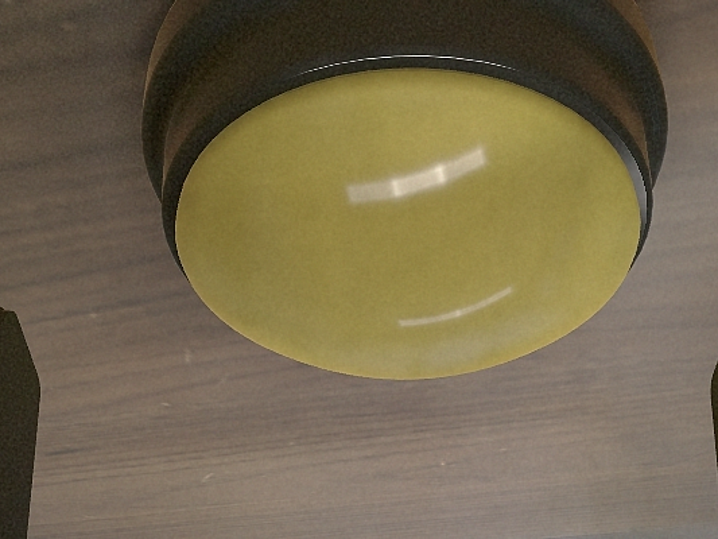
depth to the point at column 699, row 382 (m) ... 0.22
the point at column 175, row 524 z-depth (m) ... 0.31
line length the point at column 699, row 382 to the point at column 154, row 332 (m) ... 0.15
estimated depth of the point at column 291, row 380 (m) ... 0.22
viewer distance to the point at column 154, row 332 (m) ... 0.20
